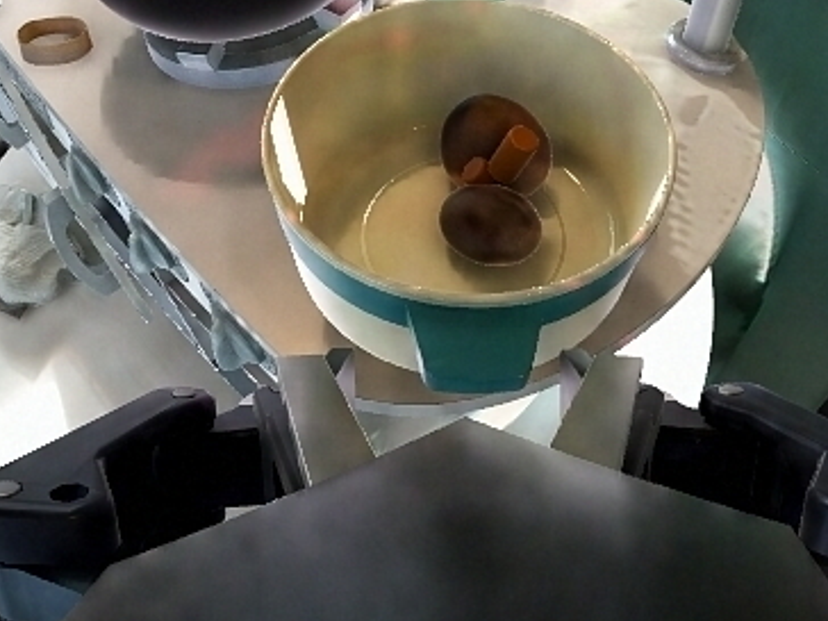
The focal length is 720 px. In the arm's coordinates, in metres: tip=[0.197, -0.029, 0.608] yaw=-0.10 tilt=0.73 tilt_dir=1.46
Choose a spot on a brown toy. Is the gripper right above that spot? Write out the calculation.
Brown toy: pixel (494, 153)
Spot straight below the gripper: (450, 608)
Gap right in the picture: about 0.014 m
Gap up in the picture: about 0.093 m
Picture right, in the arm's axes = (cos(yaw), sin(yaw)) = (cos(-0.10), sin(-0.10)) = (0.995, -0.100)
Picture up, in the arm's axes = (-sin(yaw), cos(yaw)) = (0.100, 0.995)
Move = gap right * picture right + gap up * picture up = 0.014 * (0.995, -0.100) + 0.093 * (0.100, 0.995) = (0.023, 0.091) m
New position = tip + move = (0.197, -0.029) + (0.023, 0.091) = (0.220, 0.062) m
Distance to move = sqrt(0.023^2 + 0.091^2) = 0.094 m
Lined up (within 0.02 m)? 0.094 >= 0.02, so no
